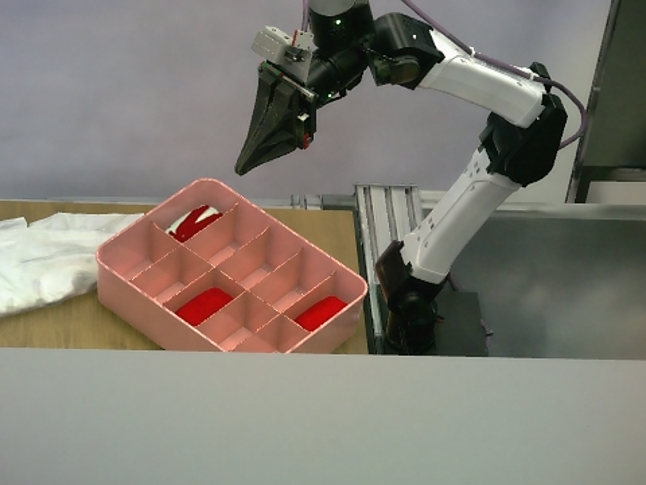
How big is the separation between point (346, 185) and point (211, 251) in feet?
0.85

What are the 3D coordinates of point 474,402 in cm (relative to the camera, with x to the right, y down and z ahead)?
(13.5, 14.2, 248.0)

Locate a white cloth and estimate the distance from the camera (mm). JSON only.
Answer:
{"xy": [34, 266], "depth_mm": 3750}

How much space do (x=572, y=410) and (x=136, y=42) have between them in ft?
4.58

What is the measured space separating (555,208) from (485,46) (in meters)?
0.29

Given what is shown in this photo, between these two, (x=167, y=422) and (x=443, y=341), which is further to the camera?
(x=443, y=341)

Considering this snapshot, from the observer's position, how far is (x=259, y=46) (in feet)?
10.62

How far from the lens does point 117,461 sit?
8.205ft

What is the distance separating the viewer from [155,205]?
3.88 metres

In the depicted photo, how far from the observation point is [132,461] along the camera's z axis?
8.210 ft

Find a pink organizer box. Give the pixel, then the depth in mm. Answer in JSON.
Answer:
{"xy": [269, 298], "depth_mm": 3746}

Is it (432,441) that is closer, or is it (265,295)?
(432,441)

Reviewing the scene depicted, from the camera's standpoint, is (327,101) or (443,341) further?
(443,341)

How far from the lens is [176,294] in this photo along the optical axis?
3.66 metres

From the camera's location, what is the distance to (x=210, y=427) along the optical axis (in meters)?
2.48

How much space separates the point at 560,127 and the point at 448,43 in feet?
0.61

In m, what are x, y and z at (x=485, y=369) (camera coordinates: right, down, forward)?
(0.143, 0.112, 2.451)

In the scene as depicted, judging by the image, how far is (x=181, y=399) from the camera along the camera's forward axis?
8.034ft

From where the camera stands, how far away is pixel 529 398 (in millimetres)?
2482
